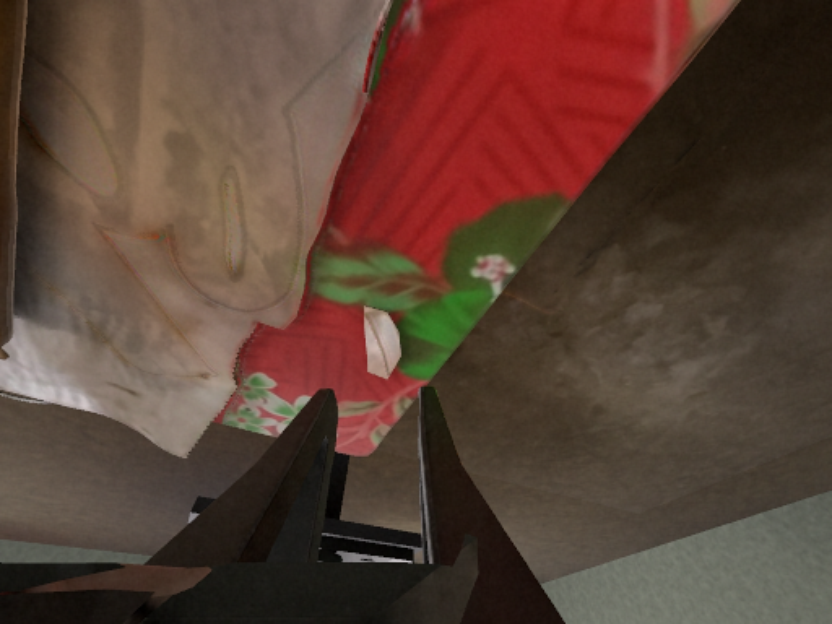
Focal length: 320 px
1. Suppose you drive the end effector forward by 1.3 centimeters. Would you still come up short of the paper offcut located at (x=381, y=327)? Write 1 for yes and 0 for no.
1
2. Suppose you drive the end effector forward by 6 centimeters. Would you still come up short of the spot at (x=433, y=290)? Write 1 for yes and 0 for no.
0
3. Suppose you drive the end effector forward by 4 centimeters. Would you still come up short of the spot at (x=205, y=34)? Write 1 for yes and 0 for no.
0
